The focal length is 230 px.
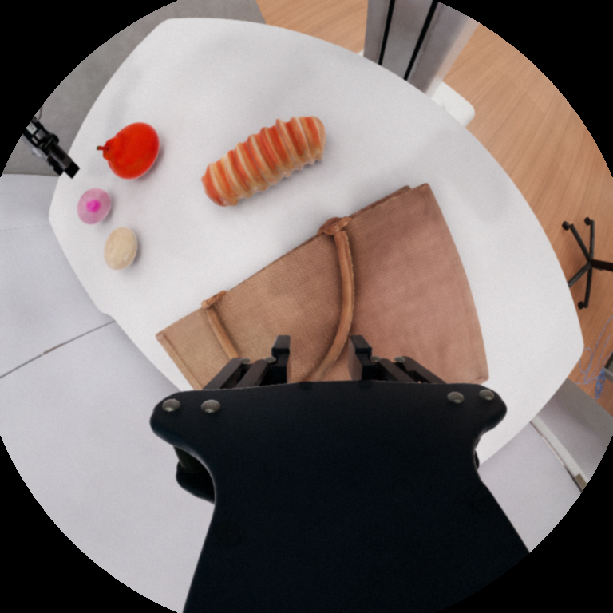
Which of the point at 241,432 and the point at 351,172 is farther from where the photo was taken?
the point at 351,172

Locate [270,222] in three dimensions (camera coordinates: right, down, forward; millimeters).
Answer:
(-41, -96, 246)

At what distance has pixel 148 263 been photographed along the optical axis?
0.28 m

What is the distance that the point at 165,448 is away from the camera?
0.25 meters

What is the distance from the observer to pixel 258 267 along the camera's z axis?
0.26 meters

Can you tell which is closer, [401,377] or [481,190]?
[401,377]

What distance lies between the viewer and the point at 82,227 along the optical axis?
286 mm

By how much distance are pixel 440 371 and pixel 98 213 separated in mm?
534

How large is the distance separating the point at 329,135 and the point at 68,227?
0.57m

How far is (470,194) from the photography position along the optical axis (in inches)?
7.99

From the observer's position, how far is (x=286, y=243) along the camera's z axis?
25.0cm

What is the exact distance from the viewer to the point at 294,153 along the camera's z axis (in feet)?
0.60

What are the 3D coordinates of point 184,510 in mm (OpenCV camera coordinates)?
(-167, 279, 192)

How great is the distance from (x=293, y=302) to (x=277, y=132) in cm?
17.9

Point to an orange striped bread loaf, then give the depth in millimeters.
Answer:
(243,176), 195 millimeters

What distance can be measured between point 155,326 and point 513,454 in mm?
717

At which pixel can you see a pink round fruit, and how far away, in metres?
(94, 200), 0.218 metres

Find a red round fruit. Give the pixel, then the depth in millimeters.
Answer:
(128, 156), 185 millimeters

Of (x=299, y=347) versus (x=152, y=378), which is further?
(x=152, y=378)

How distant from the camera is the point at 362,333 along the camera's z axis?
245 millimetres
